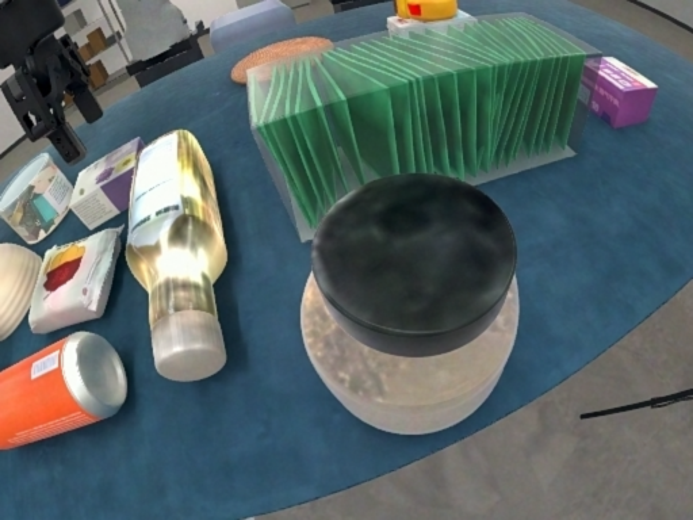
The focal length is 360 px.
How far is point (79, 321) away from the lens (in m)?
0.232

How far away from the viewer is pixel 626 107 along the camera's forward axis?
246 mm

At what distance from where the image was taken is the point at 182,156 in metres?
0.238

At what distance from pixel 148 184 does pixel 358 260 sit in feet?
0.630

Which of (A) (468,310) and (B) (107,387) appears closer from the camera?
(A) (468,310)

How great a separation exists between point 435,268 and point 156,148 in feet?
0.831

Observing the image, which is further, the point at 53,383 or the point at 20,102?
the point at 20,102

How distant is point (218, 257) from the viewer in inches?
8.49

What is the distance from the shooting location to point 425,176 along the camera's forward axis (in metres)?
0.123

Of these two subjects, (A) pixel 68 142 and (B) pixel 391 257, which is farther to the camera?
(A) pixel 68 142

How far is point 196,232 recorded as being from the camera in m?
0.199

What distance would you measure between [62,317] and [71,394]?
0.365 feet

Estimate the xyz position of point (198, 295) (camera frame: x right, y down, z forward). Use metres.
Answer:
(-0.080, 0.019, 0.181)

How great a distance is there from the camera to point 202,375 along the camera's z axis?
0.581 feet

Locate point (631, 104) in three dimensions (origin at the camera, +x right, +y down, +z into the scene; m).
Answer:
(0.274, -0.149, 0.244)

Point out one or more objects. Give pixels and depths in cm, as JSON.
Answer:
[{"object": "orange soda can", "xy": [33, 412], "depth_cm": 14.5}, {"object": "white packet", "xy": [56, 290], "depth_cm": 22.5}, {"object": "bottle", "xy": [165, 190], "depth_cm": 21.2}]

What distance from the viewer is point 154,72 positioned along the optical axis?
66.8 centimetres

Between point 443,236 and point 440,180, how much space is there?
26 millimetres
